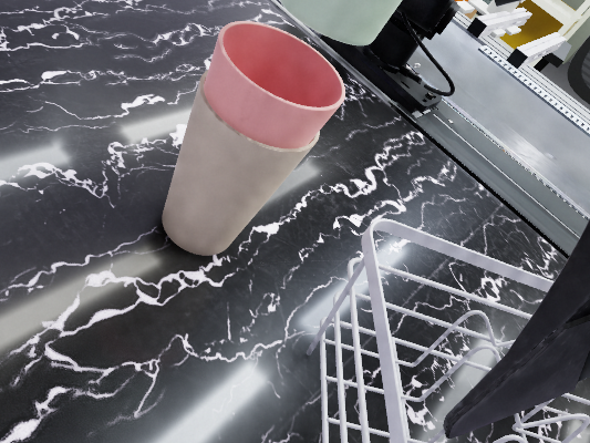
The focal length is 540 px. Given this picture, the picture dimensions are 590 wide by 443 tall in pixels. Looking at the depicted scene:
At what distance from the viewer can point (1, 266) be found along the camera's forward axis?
0.338 m

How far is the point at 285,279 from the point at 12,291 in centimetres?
20.7

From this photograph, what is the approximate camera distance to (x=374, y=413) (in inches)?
15.88

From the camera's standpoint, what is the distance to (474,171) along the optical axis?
743 millimetres

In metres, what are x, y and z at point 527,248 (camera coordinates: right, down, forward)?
(0.278, 0.033, 0.675)

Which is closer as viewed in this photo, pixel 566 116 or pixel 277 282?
pixel 277 282

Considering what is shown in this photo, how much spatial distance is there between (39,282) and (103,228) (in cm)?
6.8

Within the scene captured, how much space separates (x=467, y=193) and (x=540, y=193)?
0.152 metres

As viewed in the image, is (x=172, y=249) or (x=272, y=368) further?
(x=172, y=249)

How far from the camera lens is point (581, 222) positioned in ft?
2.563

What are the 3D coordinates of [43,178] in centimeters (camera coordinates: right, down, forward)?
(-19.1, -3.2, 40.0)

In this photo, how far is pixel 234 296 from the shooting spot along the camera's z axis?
16.25 inches

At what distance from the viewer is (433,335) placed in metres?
0.491

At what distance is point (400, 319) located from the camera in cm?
48.4

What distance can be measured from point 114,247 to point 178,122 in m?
0.177

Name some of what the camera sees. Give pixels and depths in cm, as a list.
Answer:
- pinkish red cup (271, 82): 39.0 cm
- tall beige cup (229, 193): 36.3 cm
- white wire dish rack (399, 407): 26.1 cm

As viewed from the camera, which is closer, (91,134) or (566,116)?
(91,134)

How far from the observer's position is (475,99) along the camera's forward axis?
0.930 meters
